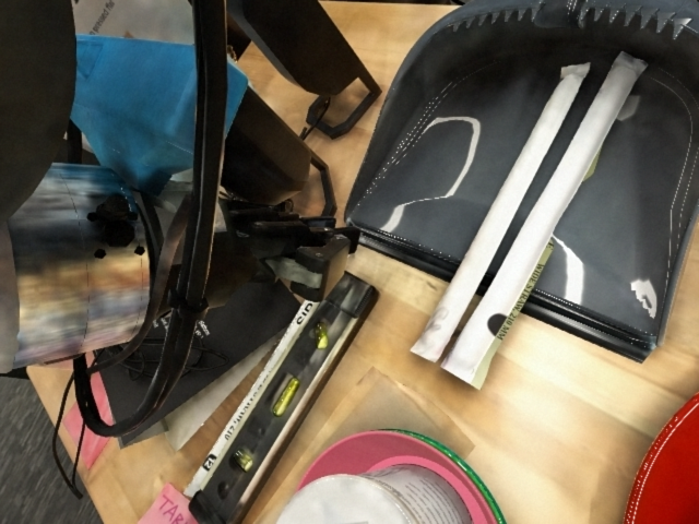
Query: Estimate depth: the spot at pixel column 157, row 372.
Result: 141 mm.
Query: In this image, which is closer: the white paper wrapped straw near column 477, row 350 or the black spirit level near column 264, row 428?
Result: The white paper wrapped straw.
Query: Let me know the depth of the black speaker near column 283, row 37.
Result: 315 mm.
Query: Estimate, in the real 3D scene, the distance from the white paper wrapped straw near column 477, row 350 to the black spirit level near column 264, row 428.
Result: 171 mm.
